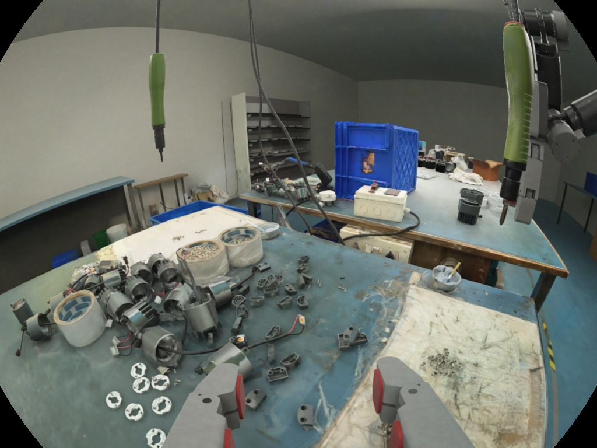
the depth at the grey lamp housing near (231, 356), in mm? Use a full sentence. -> The estimated depth of the grey lamp housing near (231, 356) from the camera is 212 mm.
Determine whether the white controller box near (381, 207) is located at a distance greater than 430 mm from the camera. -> Yes
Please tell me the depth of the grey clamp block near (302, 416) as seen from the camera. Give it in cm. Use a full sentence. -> From the viewpoint of this photo, the grey clamp block near (302, 416) is 17.5 cm away.
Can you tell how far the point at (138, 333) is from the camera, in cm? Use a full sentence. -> From the viewpoint of this photo, the point at (138, 333) is 24.8 cm away.
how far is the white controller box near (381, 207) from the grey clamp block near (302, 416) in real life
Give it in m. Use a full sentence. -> The direct distance between the grey clamp block near (302, 416) and the white controller box near (381, 207) works out to 0.616 m.
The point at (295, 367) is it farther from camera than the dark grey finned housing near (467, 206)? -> No
